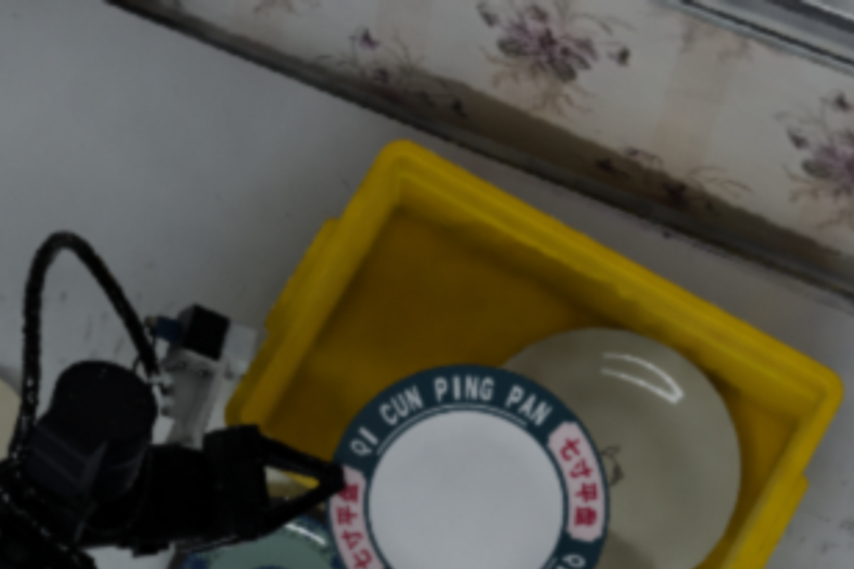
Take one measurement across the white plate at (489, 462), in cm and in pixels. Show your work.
True size ~ 18.3 cm
Edge pixels: (325, 503), (609, 503)
Size in pixels = 609 - 325 = 284 px
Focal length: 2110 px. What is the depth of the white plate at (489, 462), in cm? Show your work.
Distance from the camera = focal length * true size / size in pixels = 2110 * 18.3 / 284 = 136.0 cm
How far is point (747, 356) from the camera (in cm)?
148.2
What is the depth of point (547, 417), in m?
1.370
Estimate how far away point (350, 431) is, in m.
1.358
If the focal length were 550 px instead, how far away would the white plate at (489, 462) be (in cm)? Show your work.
Distance from the camera = focal length * true size / size in pixels = 550 * 18.3 / 284 = 35.4 cm
